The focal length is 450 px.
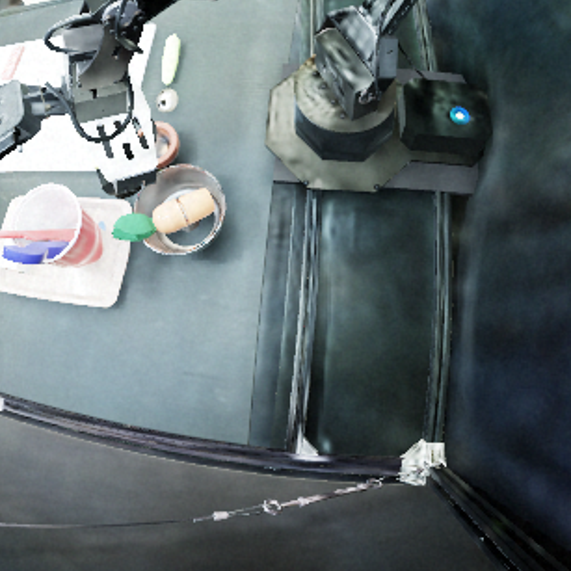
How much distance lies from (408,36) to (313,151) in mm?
268

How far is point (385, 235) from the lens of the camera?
0.560 meters

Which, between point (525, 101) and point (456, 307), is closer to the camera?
point (525, 101)

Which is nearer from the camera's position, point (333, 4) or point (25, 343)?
point (25, 343)

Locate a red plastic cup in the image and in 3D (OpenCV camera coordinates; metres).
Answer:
(82,250), at (-0.244, -0.040, 0.506)

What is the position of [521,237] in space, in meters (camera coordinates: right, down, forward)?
(0.192, -0.034, 0.331)

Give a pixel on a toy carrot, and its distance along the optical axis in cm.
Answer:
[138,224], 51.8 cm

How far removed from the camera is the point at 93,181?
600mm

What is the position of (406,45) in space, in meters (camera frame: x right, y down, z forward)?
(0.196, -0.355, 0.604)

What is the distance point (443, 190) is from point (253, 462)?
401 millimetres

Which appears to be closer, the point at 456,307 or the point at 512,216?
the point at 512,216

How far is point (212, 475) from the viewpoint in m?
0.454

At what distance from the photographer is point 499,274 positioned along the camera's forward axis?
1.204 ft

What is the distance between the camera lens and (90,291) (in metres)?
0.570

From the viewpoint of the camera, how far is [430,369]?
1.718 feet

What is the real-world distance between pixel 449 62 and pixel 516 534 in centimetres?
60.3

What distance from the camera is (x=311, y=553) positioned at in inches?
10.91

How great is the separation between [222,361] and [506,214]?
36.1cm

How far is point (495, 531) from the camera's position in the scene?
0.807 feet
